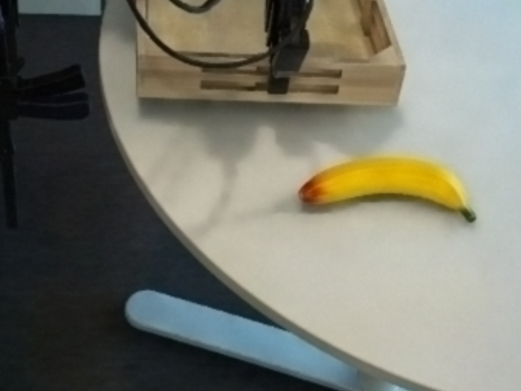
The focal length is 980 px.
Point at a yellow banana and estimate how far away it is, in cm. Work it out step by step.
Pixel: (413, 172)
Edges: (315, 175), (465, 193)
Size in the image = √((465 - 315)² + (193 - 175)²) = 151 px
Real size ≈ 15.8 cm
Distance from the camera = focal length × real size / size in the image = 980 × 15.8 / 151 = 102.5 cm
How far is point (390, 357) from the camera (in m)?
0.889
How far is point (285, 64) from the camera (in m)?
0.959
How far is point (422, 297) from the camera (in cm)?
94.1
